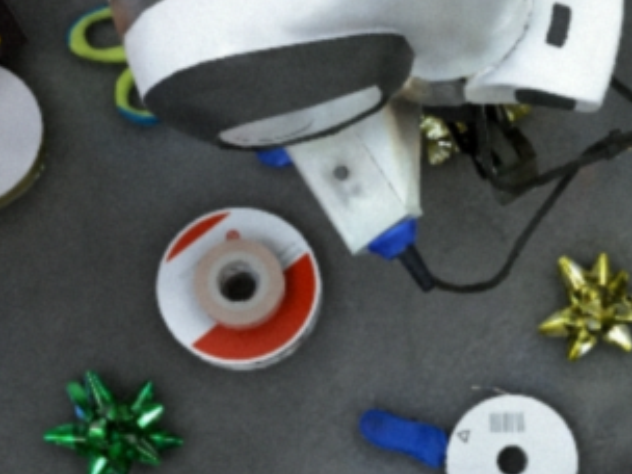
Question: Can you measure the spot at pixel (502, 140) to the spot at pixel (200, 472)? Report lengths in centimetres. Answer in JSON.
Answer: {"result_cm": 28.5}

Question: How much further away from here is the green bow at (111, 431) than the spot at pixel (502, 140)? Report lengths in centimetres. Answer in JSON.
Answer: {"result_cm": 10.0}

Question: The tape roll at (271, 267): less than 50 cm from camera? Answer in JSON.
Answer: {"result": false}

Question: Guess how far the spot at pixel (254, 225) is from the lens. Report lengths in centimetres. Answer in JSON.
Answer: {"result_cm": 77.9}

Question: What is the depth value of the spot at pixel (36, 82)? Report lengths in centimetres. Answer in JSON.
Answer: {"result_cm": 83.3}

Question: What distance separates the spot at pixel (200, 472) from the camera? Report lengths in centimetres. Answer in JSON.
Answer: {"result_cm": 77.3}

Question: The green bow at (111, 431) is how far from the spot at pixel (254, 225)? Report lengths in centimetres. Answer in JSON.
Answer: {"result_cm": 15.2}

